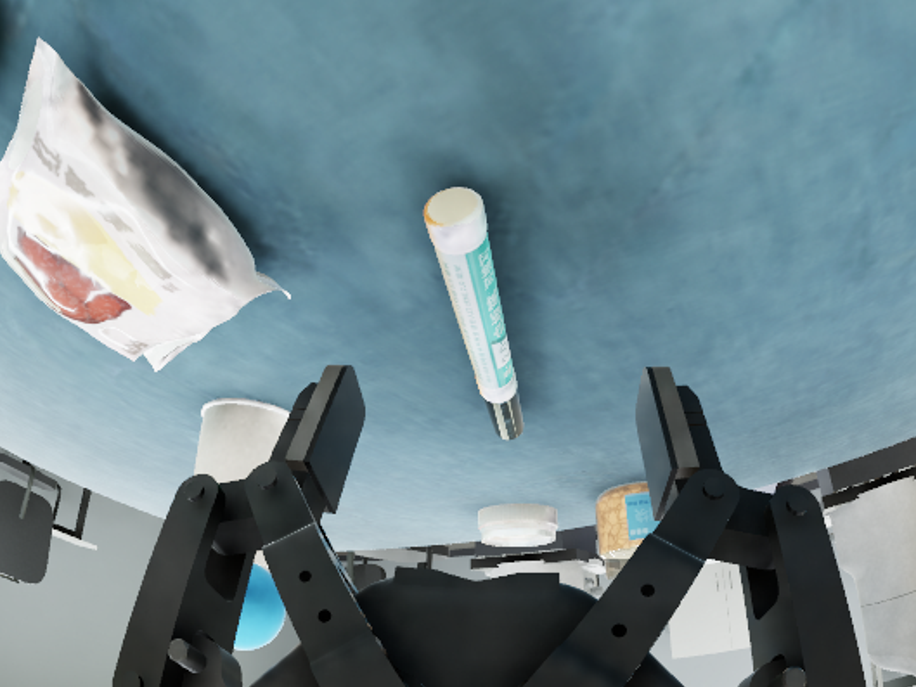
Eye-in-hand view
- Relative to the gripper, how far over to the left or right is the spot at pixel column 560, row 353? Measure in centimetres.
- Roughly 2.1 centimetres right.
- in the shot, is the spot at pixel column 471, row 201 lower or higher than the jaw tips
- In the shot, the spot at pixel column 471, row 201 appears higher than the jaw tips.
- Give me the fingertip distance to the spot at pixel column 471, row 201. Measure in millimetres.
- I'd put it at 51 millimetres.
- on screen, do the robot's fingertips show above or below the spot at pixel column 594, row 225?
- The robot's fingertips appear below the spot at pixel column 594, row 225 in the photo.
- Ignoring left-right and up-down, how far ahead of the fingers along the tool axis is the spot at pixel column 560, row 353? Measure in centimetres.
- Approx. 5.1 centimetres.
